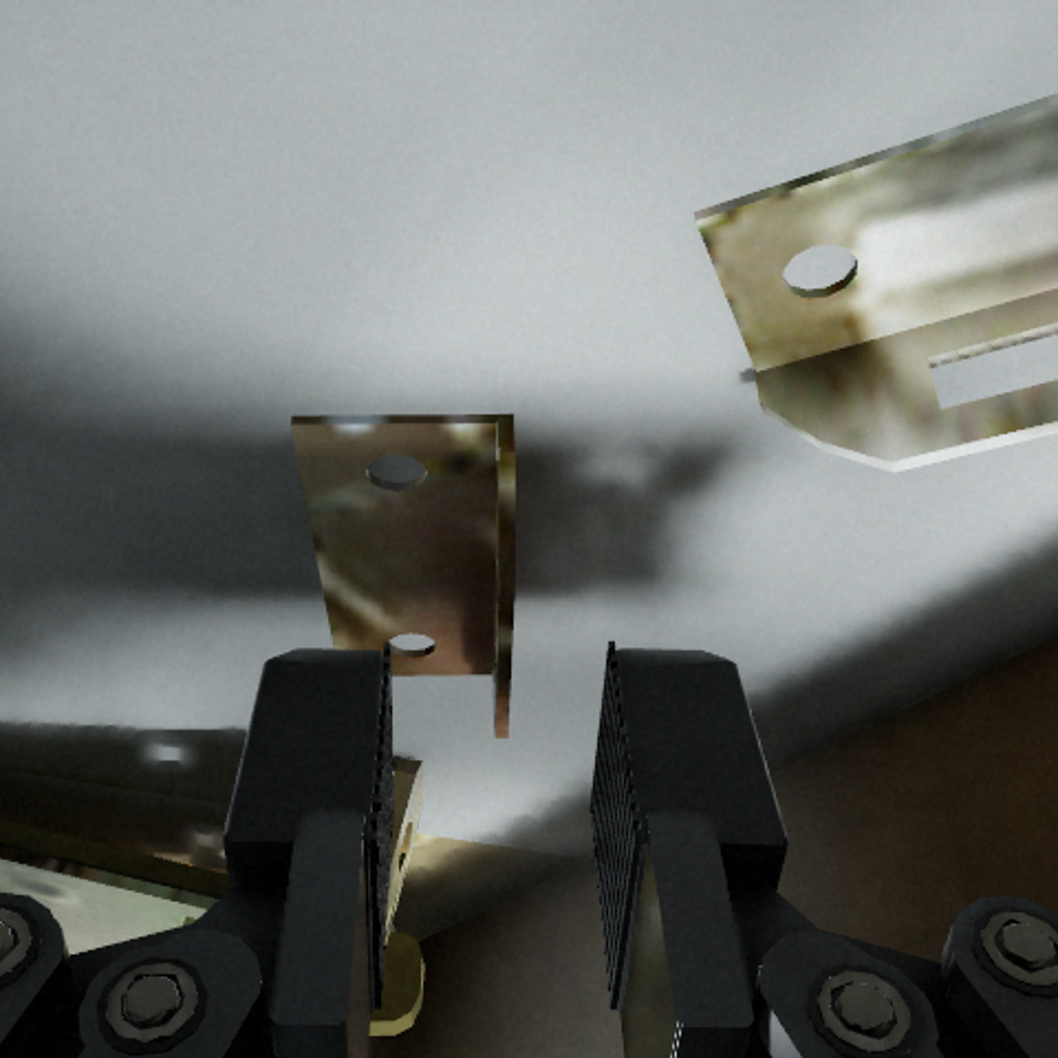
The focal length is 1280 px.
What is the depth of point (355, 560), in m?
0.110
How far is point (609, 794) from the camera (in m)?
0.086
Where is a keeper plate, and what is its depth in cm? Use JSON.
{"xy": [437, 574], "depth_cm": 11.2}
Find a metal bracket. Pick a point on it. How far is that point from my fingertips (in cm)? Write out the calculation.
Where the fingertips would meet: pixel (495, 695), depth ~ 9.6 cm
Metal bracket: pixel (1037, 225), depth ~ 7.9 cm
Forward = object depth - fingertip depth = 7.9 - 9.6 = -1.7 cm
Right of the fingertips ~ 3.3 cm
Down from the fingertips ~ -3.1 cm
Total distance = sqrt(forward**2 + right**2 + down**2) = sqrt((-1.7)**2 + 3.3**2 + (-3.1)**2) = 4.8 cm
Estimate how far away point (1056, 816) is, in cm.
11.5
